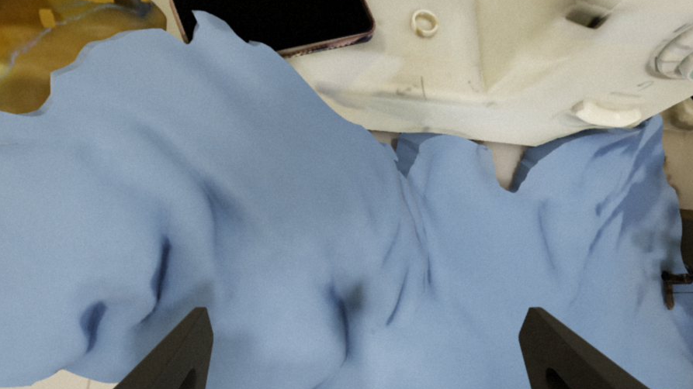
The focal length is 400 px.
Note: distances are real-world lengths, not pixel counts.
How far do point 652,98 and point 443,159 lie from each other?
168 mm

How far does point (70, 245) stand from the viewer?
8.69 inches

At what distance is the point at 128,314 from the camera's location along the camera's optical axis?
0.242 meters

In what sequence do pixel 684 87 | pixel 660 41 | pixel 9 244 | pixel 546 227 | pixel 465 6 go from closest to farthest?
pixel 9 244, pixel 660 41, pixel 684 87, pixel 465 6, pixel 546 227

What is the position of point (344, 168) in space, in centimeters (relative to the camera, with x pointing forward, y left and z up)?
(25.7, 0.1, 1.7)

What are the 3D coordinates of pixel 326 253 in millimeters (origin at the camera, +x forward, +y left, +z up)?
(250, 13, -36)

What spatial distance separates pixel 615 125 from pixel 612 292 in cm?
16.0

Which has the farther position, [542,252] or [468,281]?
[542,252]

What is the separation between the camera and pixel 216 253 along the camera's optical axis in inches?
9.13

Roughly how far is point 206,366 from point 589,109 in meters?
0.338

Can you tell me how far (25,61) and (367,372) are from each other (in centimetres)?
33.7

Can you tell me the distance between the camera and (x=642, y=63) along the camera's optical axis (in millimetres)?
277

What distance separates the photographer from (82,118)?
232 millimetres

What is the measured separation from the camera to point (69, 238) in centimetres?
22.0

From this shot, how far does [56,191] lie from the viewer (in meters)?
0.222

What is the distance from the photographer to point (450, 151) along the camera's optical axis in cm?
37.2

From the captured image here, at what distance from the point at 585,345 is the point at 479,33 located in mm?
315

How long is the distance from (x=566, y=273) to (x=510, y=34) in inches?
8.87

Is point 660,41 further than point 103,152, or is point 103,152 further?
point 660,41

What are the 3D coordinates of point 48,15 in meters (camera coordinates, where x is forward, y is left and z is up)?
(0.296, 0.230, 0.138)

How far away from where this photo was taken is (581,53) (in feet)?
0.872

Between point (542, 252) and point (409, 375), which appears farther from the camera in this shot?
point (542, 252)

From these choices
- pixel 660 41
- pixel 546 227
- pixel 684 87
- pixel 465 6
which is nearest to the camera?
pixel 660 41
